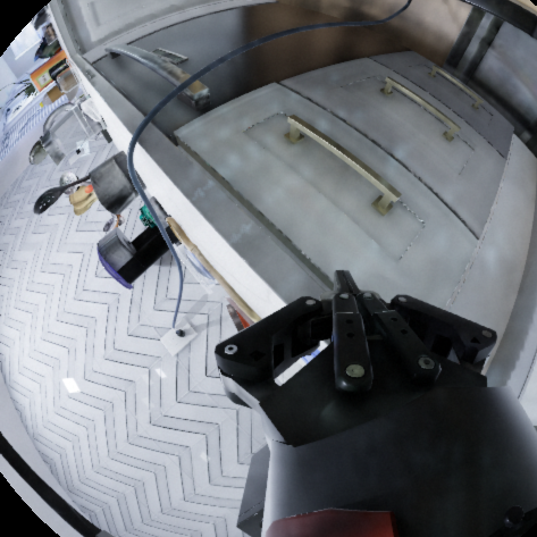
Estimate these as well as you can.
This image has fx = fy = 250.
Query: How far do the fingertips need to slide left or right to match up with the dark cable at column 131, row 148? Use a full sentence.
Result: Laterally, the dark cable at column 131, row 148 lies away from the gripper tips by 22.4 cm to the left.
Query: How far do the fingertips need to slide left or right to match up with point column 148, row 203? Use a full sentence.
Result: Laterally, point column 148, row 203 lies away from the gripper tips by 24.5 cm to the left.
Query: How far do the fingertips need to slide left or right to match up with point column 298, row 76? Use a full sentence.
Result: Laterally, point column 298, row 76 lies away from the gripper tips by 2.9 cm to the left.
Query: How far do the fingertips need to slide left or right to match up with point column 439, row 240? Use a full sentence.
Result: Laterally, point column 439, row 240 lies away from the gripper tips by 13.2 cm to the right.
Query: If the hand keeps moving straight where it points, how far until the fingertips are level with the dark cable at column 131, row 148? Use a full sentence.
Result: Depth-wise, along the approach, the dark cable at column 131, row 148 lies in front of the fingers by 9.9 cm.
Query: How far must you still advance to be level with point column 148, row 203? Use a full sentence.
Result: In the gripper's forward direction, the gap from the tips to point column 148, row 203 measures 16.0 cm.
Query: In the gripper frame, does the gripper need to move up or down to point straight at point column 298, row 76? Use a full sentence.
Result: For pointing at point column 298, row 76, the required vertical shift in gripper coordinates is up.
